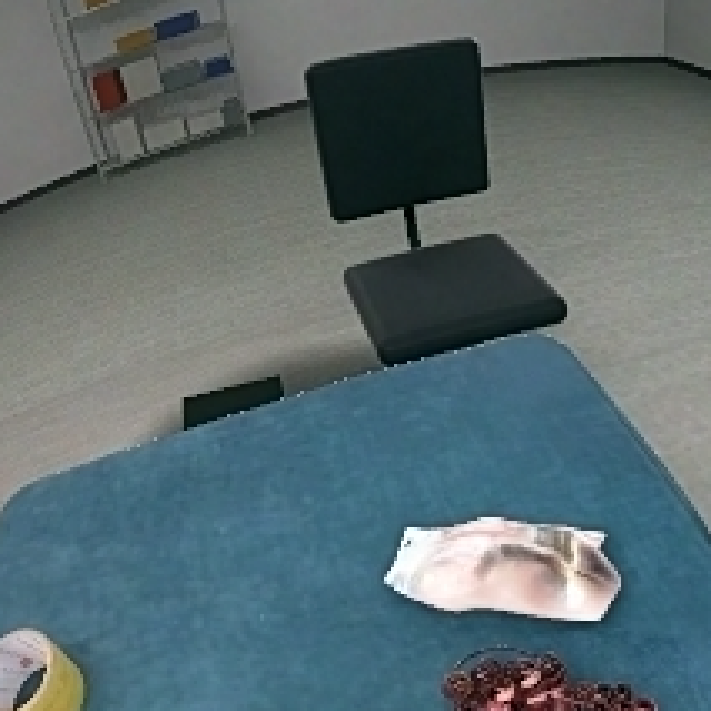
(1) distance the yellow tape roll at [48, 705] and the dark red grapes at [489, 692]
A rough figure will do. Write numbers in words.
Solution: thirty-six centimetres
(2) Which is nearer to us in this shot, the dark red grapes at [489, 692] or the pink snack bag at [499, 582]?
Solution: the dark red grapes
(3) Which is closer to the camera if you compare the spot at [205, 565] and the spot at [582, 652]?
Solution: the spot at [582, 652]
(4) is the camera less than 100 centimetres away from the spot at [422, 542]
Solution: yes
